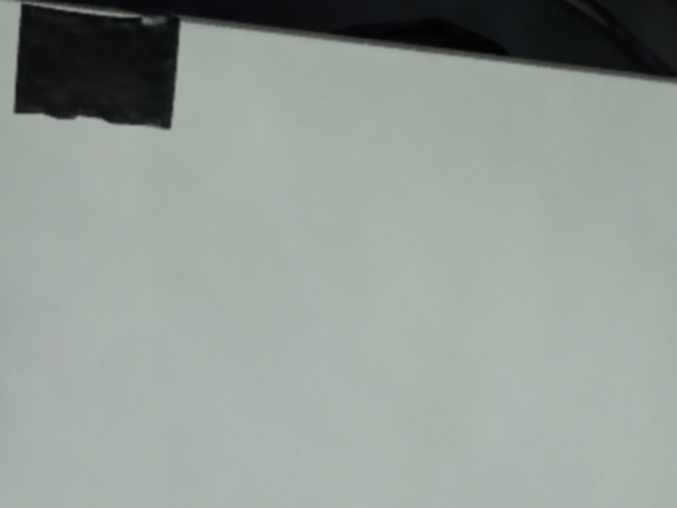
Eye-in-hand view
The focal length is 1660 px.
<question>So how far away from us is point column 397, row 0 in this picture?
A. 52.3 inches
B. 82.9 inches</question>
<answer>A. 52.3 inches</answer>
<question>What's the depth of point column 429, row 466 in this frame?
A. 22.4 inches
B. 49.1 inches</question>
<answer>A. 22.4 inches</answer>
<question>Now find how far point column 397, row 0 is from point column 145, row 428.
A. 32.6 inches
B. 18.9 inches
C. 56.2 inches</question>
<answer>A. 32.6 inches</answer>
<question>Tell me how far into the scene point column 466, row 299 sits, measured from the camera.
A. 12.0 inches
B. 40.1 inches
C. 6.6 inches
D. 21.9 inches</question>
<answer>D. 21.9 inches</answer>
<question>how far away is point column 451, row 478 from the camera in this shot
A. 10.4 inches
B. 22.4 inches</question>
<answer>B. 22.4 inches</answer>
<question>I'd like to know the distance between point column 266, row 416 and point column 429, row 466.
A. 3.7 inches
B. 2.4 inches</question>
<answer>B. 2.4 inches</answer>
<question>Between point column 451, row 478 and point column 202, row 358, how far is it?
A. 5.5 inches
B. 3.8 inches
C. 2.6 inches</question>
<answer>B. 3.8 inches</answer>
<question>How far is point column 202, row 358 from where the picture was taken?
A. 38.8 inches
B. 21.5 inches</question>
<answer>B. 21.5 inches</answer>
